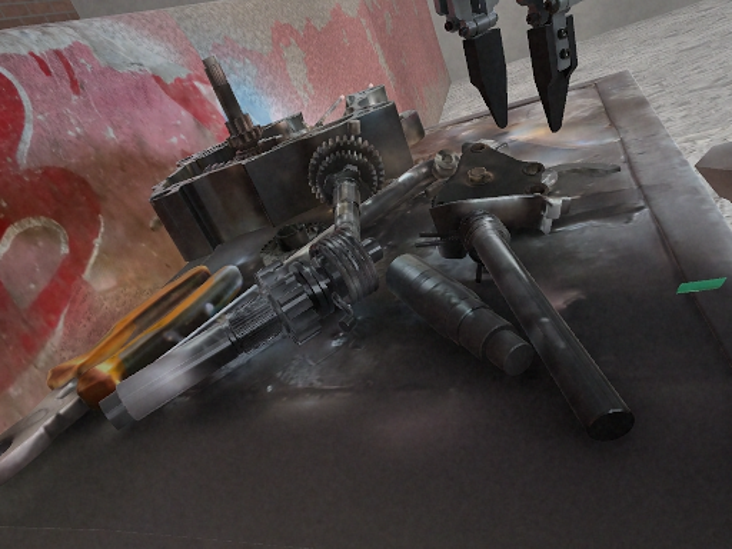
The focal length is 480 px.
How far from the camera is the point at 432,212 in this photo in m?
0.26

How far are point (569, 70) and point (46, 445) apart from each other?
34.4 centimetres

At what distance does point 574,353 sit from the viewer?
16.8 centimetres

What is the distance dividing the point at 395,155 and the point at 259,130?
16.1 centimetres

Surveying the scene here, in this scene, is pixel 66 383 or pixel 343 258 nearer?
pixel 343 258

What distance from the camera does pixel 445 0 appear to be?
0.949 feet

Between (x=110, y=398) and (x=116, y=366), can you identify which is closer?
(x=110, y=398)

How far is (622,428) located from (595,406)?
0.039ft

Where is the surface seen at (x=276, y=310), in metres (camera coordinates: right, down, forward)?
(-0.046, 0.019, 0.244)

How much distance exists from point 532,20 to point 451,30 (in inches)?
2.79

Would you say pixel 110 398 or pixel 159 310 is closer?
pixel 110 398

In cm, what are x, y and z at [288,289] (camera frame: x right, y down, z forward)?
(-4.0, 0.8, 24.5)

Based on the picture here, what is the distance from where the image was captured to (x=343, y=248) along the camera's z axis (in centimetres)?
25.5

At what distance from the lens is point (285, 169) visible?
1.377 ft

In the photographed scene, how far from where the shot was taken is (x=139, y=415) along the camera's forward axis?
0.22 metres

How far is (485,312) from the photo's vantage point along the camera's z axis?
0.646 ft

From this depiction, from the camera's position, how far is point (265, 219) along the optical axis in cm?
43.7
